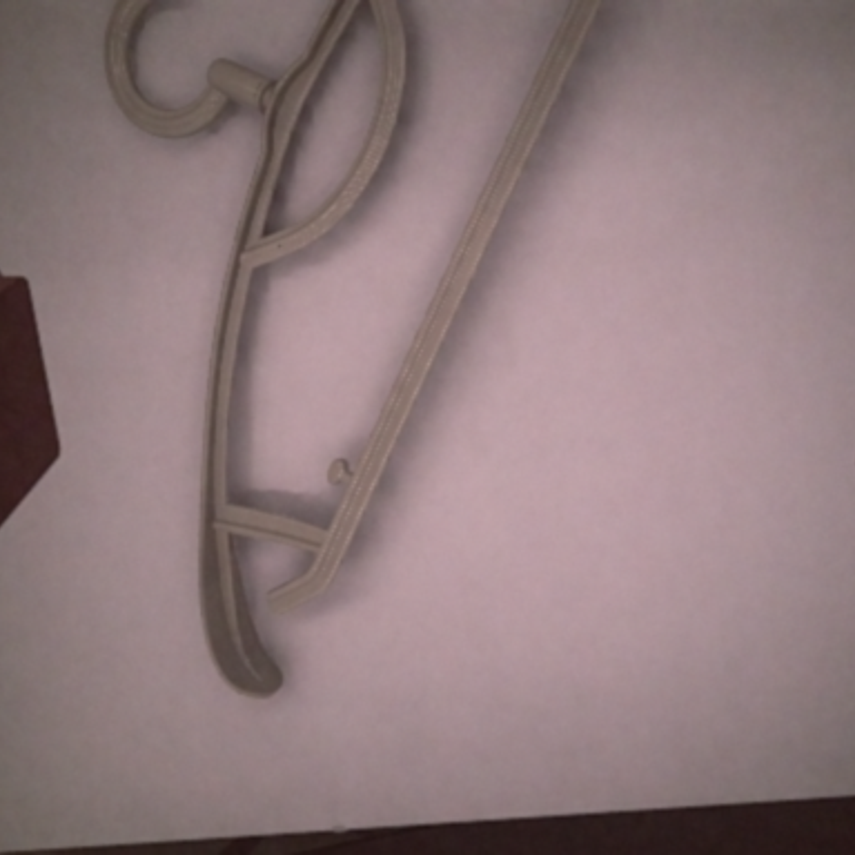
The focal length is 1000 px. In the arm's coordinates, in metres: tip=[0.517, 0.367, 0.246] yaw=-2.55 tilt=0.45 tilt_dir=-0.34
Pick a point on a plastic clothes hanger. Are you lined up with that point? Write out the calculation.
Plastic clothes hanger: at (228, 622)
Spot straight below the gripper: (671, 336)
Error right in the image ≈ -0.166 m
Error up in the image ≈ -0.113 m
Image right, in the arm's axes = (cos(yaw), sin(yaw)) = (cos(-2.55), sin(-2.55)) = (-0.830, -0.558)
Image up, in the arm's axes = (-sin(yaw), cos(yaw)) = (0.558, -0.830)
Move = error right * image right + error up * image up = -0.166 * (-0.830, -0.558) + (-0.113) * (0.558, -0.830) = (0.075, 0.186) m
Target = tip + move = (0.517, 0.367) + (0.075, 0.186) = (0.592, 0.553) m
Length of the move = sqrt(0.075^2 + 0.186^2) = 0.201 m
Lined up (within 0.02 m)? 0.201 >= 0.02, so no
